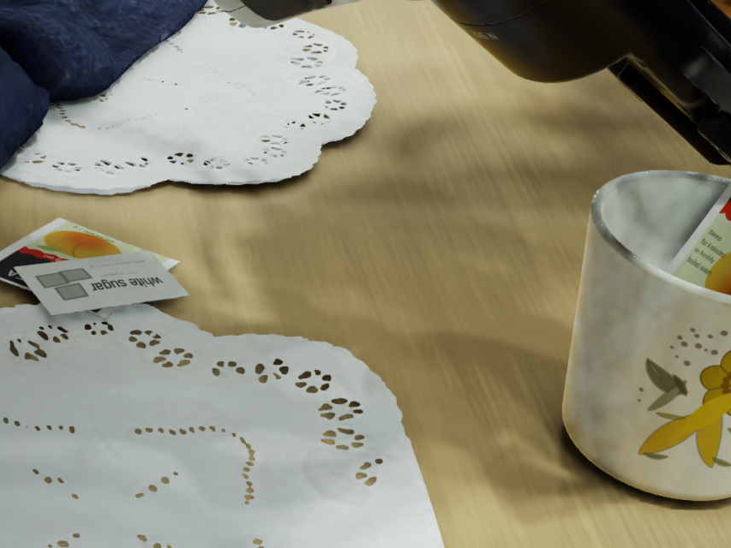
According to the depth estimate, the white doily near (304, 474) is 56.8 cm from the camera.
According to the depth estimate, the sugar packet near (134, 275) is 65.0 cm from the camera.
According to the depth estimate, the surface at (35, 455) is 55.0 cm from the camera.
